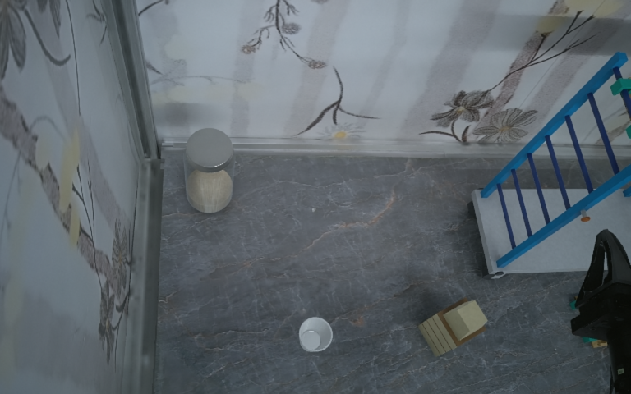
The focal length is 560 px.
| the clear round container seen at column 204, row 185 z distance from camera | 76.2 centimeters |
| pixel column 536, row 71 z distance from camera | 85.8 centimeters |
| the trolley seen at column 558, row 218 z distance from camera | 67.6 centimeters |
